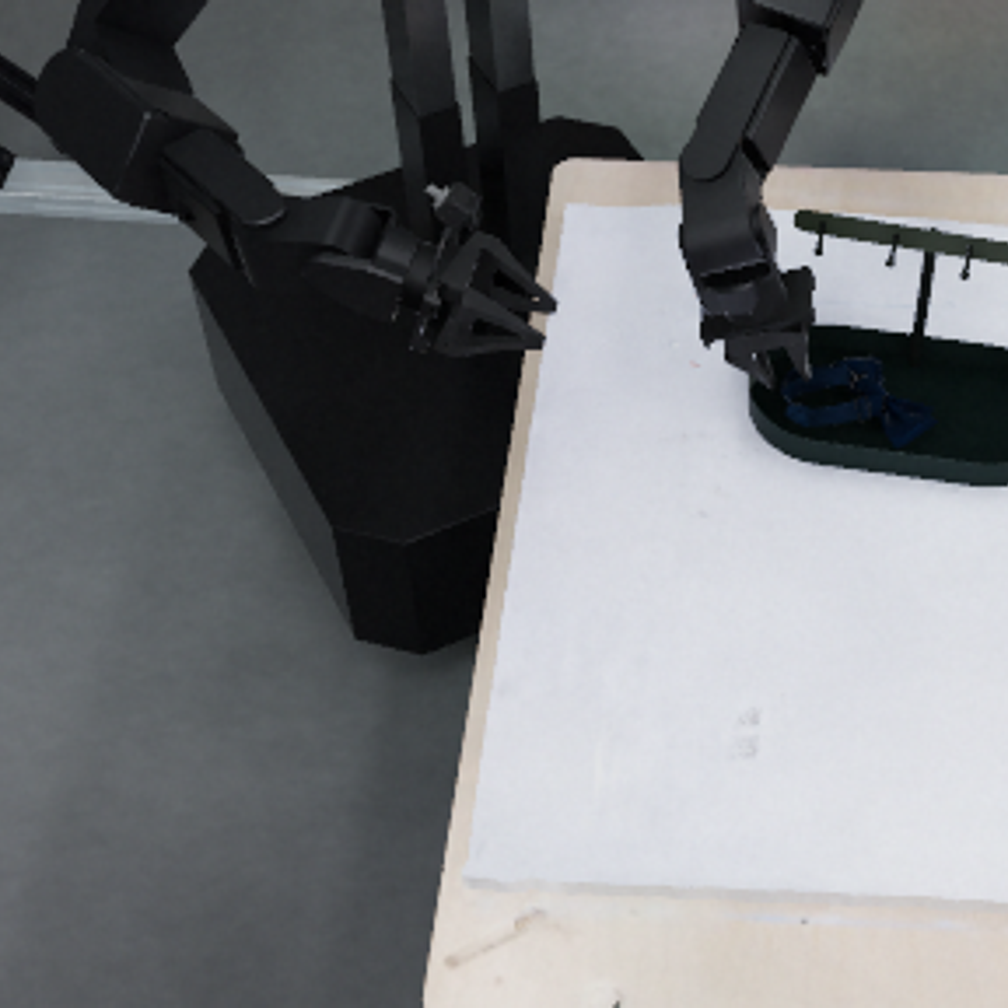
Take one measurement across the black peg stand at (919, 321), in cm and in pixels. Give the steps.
True span ≈ 22.4 cm
Endpoints: (896, 475), (934, 228)
Span in pixels = sqrt((934 - 896)^2 + (475 - 228)^2) = 250 px
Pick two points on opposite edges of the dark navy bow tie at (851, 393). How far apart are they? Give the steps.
True span ≈ 14.3 cm
Endpoints: (784, 378), (930, 412)
Span in pixels = sqrt((930 - 784)^2 + (412 - 378)^2) = 150 px
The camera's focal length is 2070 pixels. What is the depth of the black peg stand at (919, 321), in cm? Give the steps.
Depth = focal length * true span / span in pixels = 2070 * 22.4 / 250 = 185.5 cm
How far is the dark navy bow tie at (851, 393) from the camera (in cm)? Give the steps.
Depth = focal length * true span / span in pixels = 2070 * 14.3 / 150 = 197.3 cm
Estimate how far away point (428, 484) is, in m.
2.38
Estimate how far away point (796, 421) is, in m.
1.90
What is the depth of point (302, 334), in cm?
253.9
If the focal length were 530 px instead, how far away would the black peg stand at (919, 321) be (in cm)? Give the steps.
Depth = focal length * true span / span in pixels = 530 * 22.4 / 250 = 47.5 cm
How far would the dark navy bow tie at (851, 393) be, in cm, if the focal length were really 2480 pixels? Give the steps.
Depth = focal length * true span / span in pixels = 2480 * 14.3 / 150 = 236.4 cm
